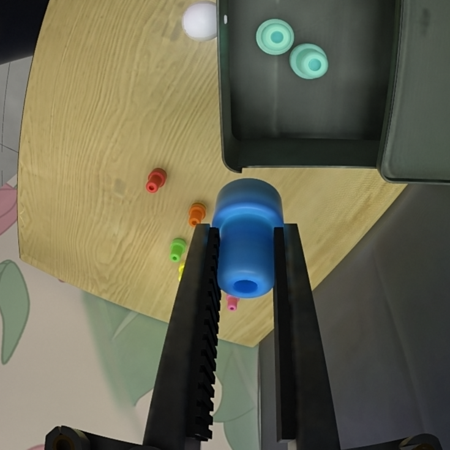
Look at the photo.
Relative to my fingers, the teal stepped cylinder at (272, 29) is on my right.
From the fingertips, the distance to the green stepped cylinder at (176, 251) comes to 15.5 inches.
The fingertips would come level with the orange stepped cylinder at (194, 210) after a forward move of 10.0 inches.
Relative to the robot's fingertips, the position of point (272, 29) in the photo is higher.
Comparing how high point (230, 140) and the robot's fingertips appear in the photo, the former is higher.
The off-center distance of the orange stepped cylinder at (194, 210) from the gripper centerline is 3.6 inches left.
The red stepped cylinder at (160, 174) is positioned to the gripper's left.
